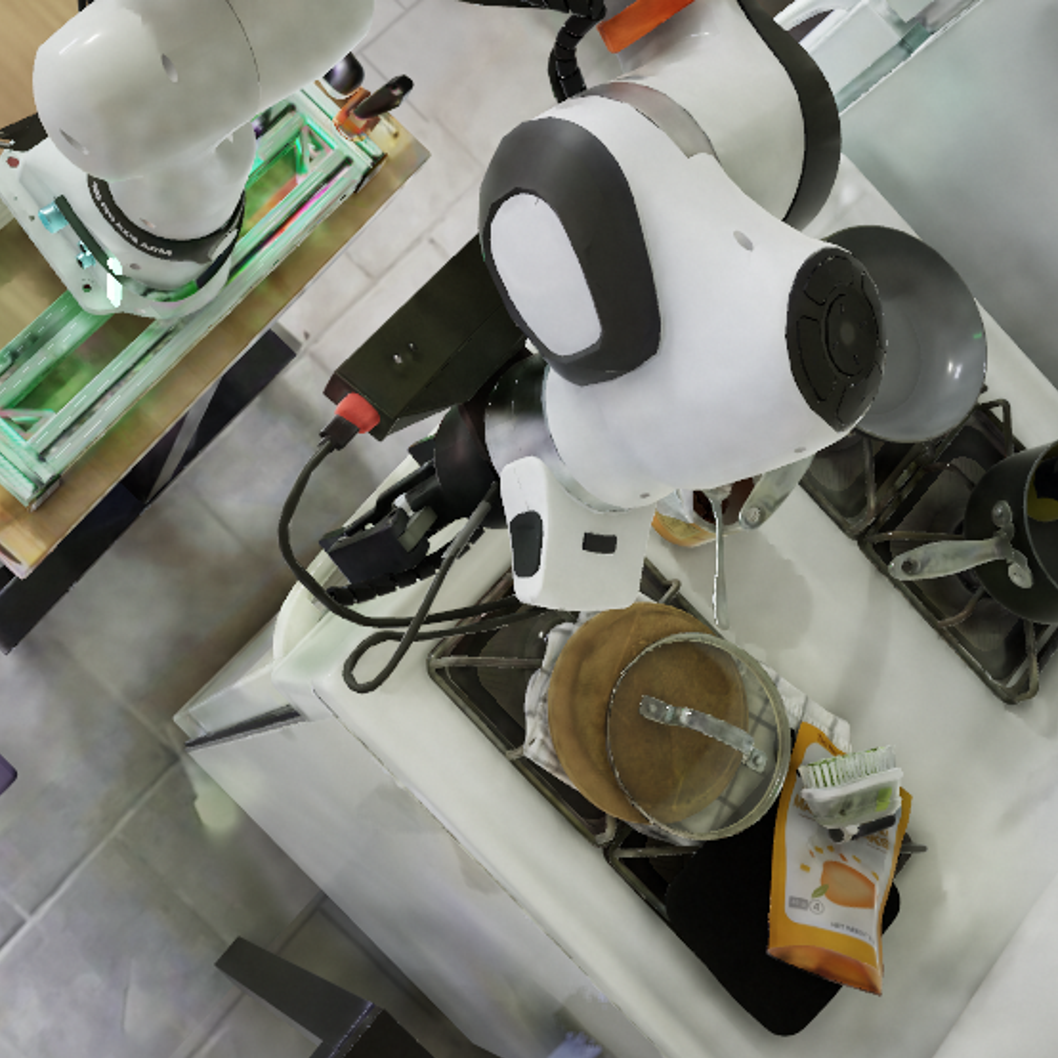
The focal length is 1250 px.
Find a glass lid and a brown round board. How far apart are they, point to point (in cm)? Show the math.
Glass lid: pixel (717, 745), depth: about 101.2 cm
Brown round board: pixel (596, 669), depth: about 101.6 cm
Offset in the image plane: about 11.4 cm
Depth offset = 101.6 - 101.2 = 0.4 cm
Distance = sqrt(offset in the image plane^2 + depth offset^2) = sqrt(11.4^2 + 0.4^2) = 11.4 cm
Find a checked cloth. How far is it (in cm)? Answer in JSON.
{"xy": [535, 694], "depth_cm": 101.6}
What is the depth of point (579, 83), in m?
0.579
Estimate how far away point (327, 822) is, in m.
1.413
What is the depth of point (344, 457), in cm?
202.0
